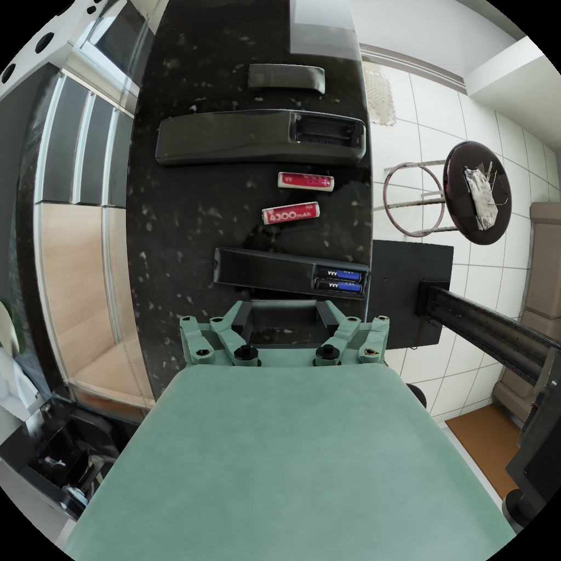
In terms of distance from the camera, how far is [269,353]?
108 mm

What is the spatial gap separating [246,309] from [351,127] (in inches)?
7.11

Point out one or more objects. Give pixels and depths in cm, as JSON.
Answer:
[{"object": "dark brown stool", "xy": [466, 153], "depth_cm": 56.5}, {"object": "large dark grey handset", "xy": [329, 144], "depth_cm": 17.6}, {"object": "plastic wrapper", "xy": [487, 212], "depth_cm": 58.4}, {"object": "red battery", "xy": [322, 182], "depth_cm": 19.9}, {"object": "dark grey battery cover", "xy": [286, 73], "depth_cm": 17.6}, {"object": "black appliance", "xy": [64, 445], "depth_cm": 37.1}]

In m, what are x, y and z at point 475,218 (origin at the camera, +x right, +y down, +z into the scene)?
(0.671, -0.213, 0.612)

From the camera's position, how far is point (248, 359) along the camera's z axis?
0.09 meters

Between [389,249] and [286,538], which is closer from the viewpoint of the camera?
[286,538]

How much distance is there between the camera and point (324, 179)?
0.20 m

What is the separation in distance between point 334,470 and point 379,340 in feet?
0.28

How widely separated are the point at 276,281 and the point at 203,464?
0.603ft

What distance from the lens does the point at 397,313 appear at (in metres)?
1.03

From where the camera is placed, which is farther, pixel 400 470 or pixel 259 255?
pixel 259 255

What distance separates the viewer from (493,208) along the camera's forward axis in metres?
0.58

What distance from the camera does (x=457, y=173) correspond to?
58.2 cm

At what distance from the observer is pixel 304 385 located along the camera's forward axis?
71 millimetres

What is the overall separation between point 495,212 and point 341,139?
82.8 centimetres

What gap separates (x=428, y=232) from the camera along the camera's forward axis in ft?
3.43

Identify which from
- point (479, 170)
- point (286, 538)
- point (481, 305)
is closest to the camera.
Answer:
point (286, 538)

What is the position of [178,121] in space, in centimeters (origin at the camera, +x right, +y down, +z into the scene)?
(-9.7, -15.2, 17.9)
